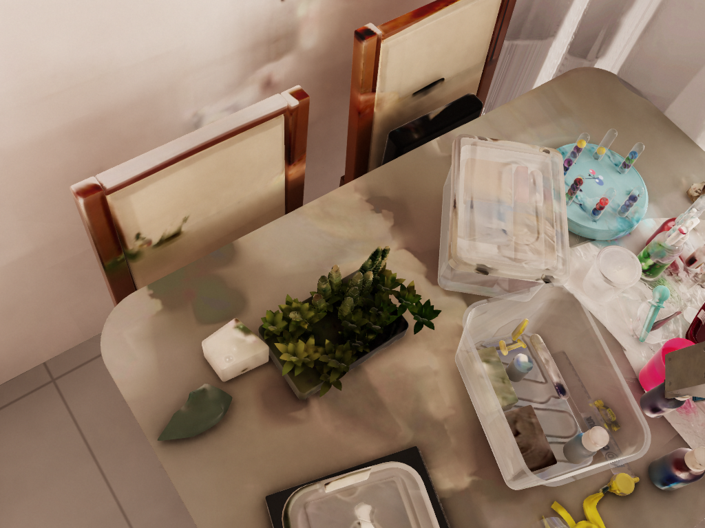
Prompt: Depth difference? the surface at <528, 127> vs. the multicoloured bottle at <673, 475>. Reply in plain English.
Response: The gap is 0.342 meters.

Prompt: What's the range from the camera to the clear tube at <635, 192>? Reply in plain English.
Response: I'd estimate 1.080 meters.

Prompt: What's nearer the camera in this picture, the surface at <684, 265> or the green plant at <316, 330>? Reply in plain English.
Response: The green plant at <316, 330> is the nearer one.

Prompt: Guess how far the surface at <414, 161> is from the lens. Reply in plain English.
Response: Looks like 1.173 meters.

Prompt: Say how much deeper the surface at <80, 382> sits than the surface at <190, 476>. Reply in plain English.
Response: 0.809 meters farther.

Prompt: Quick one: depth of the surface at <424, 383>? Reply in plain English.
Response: It's about 0.980 meters away.

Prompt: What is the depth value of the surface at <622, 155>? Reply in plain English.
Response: It's about 1.231 meters away.

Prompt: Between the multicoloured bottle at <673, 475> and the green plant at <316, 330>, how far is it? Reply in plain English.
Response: They're about 0.504 meters apart.

